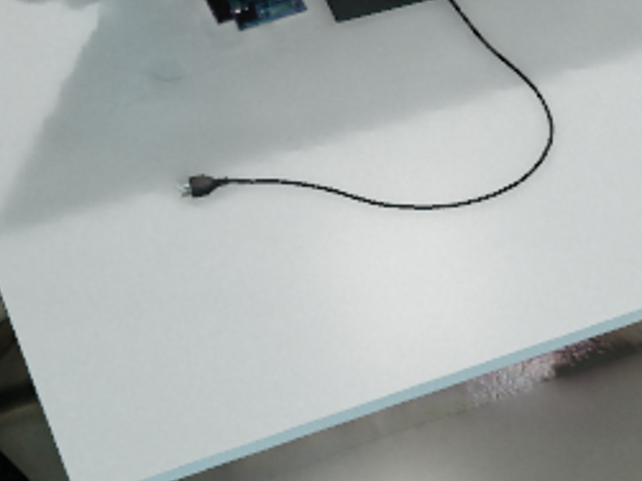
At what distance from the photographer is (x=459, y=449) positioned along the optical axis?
119.32 inches

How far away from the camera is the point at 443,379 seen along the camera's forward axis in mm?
2233

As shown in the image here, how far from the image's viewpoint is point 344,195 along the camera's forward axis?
239.6 centimetres

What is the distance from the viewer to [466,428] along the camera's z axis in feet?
10.022

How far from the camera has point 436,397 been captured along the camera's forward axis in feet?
10.145

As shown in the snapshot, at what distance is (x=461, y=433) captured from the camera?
10.003 feet
